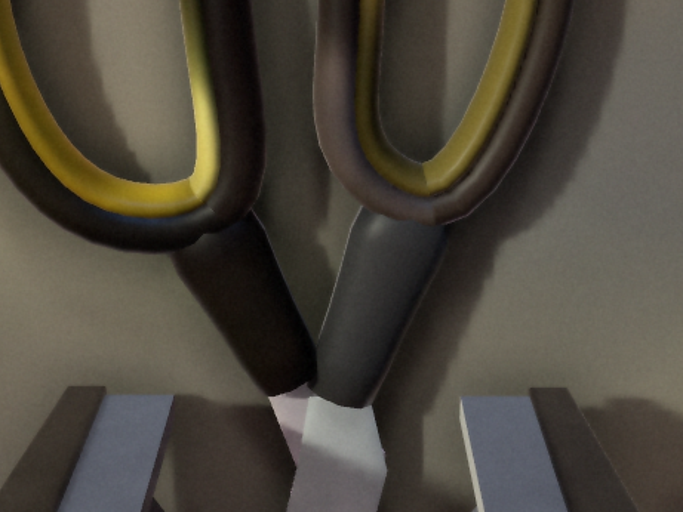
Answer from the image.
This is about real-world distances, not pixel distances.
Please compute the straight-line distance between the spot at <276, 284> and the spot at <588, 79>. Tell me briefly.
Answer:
About 4.0 cm.
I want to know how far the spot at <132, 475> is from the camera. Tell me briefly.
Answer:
Around 13.0 cm.
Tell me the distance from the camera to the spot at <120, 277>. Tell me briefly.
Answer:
It's roughly 15.4 cm from the lens.
